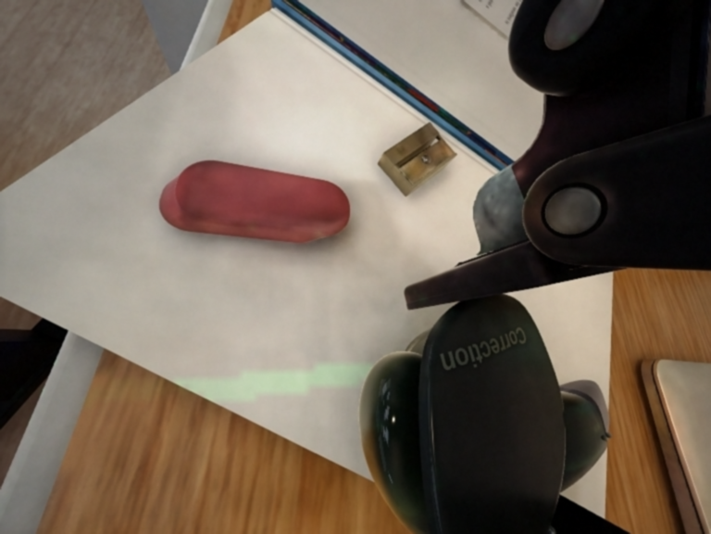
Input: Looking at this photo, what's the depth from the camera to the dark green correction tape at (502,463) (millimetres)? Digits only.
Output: 40
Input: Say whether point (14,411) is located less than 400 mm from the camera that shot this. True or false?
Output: False.
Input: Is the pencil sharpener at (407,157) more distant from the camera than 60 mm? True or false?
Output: True.
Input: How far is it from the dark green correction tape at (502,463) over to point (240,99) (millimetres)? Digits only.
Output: 133
